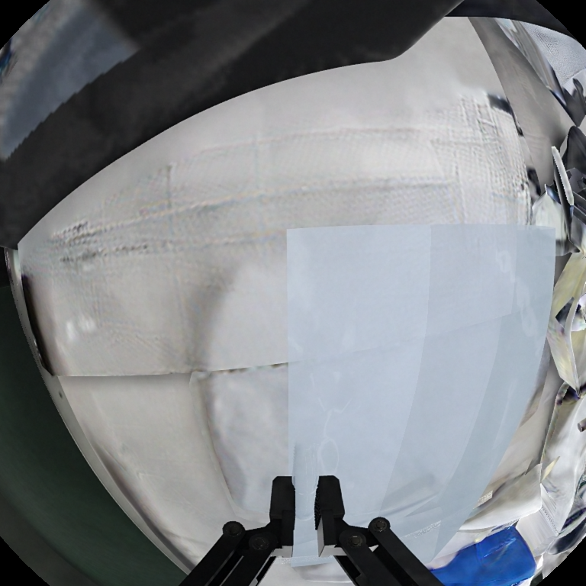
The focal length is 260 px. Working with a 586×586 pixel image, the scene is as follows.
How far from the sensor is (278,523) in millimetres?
65

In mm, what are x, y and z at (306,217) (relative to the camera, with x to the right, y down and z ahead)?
(5, -28, 95)

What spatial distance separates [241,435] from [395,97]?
172 millimetres

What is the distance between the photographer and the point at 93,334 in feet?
0.33

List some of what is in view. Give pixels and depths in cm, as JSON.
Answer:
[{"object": "loose black strips", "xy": [563, 185], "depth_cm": 5.9}]

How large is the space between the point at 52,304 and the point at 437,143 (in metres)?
0.21

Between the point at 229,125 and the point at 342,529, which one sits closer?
the point at 342,529

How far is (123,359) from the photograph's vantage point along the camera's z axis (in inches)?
4.08

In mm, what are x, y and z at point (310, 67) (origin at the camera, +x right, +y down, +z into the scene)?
(7, -92, 79)

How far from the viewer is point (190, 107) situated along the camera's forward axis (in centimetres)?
8.1

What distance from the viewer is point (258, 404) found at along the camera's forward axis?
11.3 cm

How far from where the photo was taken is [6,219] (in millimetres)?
69

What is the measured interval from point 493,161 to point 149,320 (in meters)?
0.18

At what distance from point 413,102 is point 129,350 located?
17.2 cm

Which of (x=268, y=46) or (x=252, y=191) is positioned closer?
(x=268, y=46)

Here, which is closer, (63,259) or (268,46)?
(268,46)

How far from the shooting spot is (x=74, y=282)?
0.10 meters

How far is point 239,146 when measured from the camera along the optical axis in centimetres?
9.0
